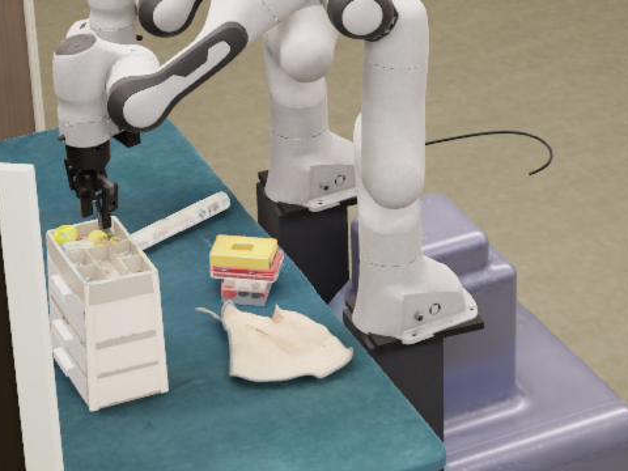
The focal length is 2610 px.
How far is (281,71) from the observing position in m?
4.957

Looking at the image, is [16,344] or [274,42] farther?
[274,42]

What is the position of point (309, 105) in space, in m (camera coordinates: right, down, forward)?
(-0.009, -0.246, 4.938)

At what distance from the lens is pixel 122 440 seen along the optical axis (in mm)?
4389

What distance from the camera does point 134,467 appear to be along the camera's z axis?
432.1 centimetres

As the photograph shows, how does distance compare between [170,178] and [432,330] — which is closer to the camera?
[432,330]

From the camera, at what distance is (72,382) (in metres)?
4.539

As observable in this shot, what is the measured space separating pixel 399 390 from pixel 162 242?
22.71 inches

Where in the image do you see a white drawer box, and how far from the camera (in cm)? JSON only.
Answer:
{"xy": [114, 353], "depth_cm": 443.3}

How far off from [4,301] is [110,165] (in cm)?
198.5

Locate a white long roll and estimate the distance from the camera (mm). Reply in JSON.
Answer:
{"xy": [174, 225], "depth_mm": 4941}

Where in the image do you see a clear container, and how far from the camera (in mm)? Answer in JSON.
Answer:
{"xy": [242, 295], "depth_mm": 4737}

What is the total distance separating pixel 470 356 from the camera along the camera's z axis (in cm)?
496.3

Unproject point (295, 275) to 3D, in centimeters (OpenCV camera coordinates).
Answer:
(-3.5, 7.4, 482.5)

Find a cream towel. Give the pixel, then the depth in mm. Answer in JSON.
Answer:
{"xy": [251, 352], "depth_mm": 4571}

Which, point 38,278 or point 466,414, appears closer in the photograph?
point 38,278

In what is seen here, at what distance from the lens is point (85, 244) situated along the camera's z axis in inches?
176.20

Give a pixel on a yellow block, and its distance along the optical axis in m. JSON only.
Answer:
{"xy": [263, 251], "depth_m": 4.745}

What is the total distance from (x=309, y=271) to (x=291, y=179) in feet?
0.666

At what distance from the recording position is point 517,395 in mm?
5060

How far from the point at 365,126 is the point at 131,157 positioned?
920 millimetres

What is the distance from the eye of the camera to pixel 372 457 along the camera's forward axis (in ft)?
14.190
